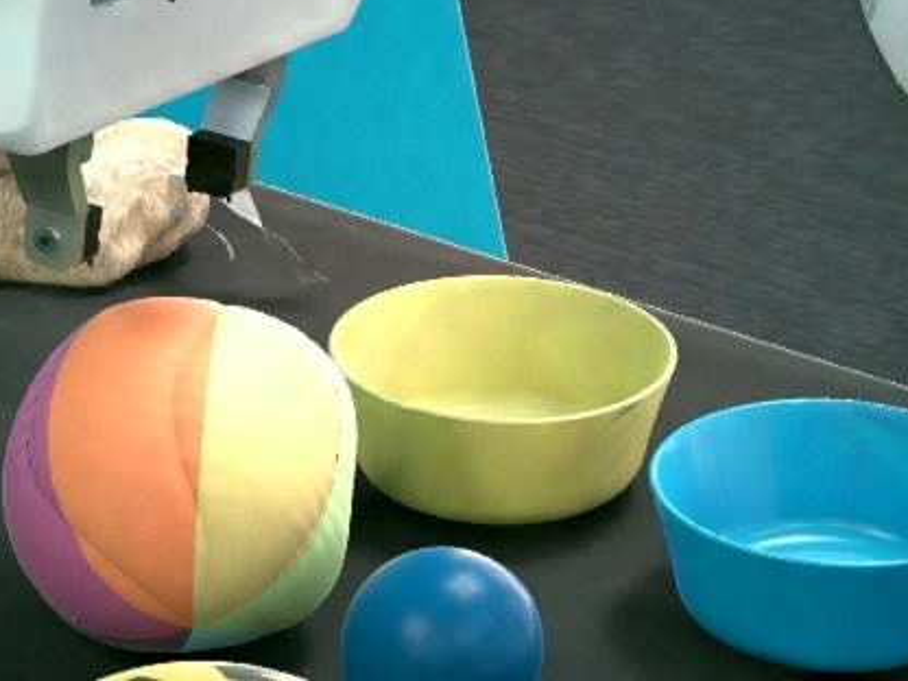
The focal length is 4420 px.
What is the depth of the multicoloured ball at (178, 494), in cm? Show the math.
Real size ≈ 10.9 cm
Opposite edges: (178, 296), (178, 652)
Size in the image = 652 - 296 = 356 px
Distance from the camera = focal length * real size / size in the image = 4420 * 10.9 / 356 = 135.3 cm
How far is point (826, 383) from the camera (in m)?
1.58
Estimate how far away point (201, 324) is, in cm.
134.9
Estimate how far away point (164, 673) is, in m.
1.06
